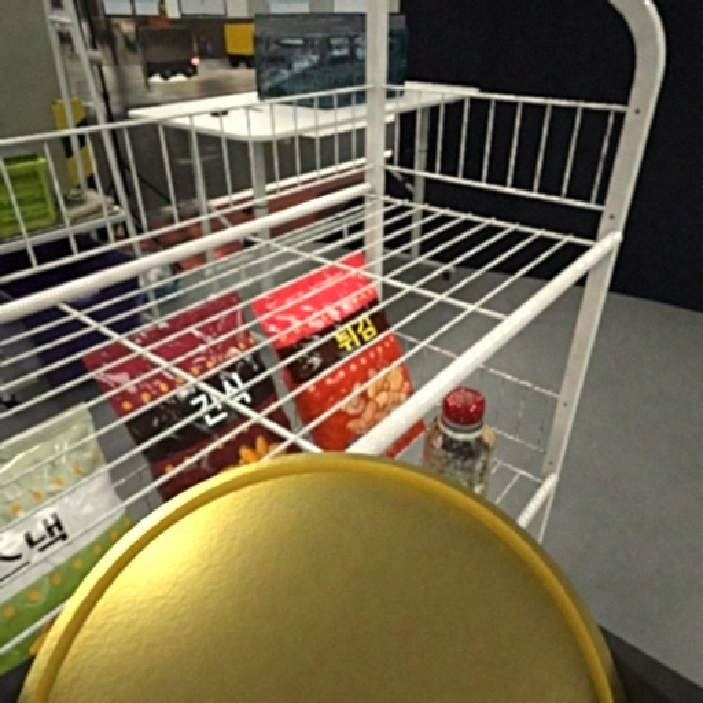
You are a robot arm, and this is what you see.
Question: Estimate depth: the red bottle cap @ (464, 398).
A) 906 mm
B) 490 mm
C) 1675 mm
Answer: B) 490 mm

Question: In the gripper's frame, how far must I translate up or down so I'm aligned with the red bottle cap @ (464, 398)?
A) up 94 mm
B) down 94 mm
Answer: B) down 94 mm

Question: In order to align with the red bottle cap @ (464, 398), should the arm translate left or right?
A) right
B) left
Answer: A) right

